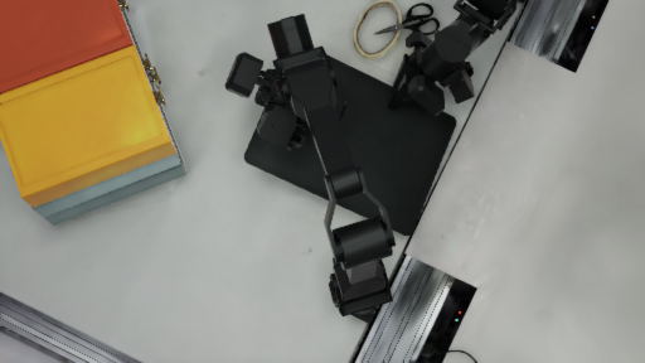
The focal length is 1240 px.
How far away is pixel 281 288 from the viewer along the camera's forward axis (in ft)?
6.714

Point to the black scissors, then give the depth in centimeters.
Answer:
(426, 15), 213.4 centimeters

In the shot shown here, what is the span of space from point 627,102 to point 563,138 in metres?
0.128

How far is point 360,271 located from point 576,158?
1.694ft

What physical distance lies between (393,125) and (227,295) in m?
0.393

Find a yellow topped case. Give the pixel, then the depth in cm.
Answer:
[115, 134], 186.0 cm

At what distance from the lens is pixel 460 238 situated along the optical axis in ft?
6.762

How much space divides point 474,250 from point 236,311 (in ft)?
1.331

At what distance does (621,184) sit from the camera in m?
2.083

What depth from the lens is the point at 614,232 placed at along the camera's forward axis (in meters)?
2.065

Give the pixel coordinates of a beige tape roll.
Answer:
(360, 52)

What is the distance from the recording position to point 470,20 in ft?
6.247

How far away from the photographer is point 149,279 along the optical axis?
6.722 feet

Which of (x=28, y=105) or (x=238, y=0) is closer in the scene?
(x=28, y=105)

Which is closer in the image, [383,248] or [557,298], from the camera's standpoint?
[383,248]

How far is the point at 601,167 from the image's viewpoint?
6.853ft

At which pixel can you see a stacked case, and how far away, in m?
(100, 187), 1.946 m

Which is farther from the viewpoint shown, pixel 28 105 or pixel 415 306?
pixel 415 306

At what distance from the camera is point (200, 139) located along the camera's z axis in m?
2.099

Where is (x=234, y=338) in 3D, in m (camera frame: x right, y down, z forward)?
(-0.143, 0.256, 2.029)

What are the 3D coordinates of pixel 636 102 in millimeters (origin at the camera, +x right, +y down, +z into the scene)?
(534, -134, 2113)
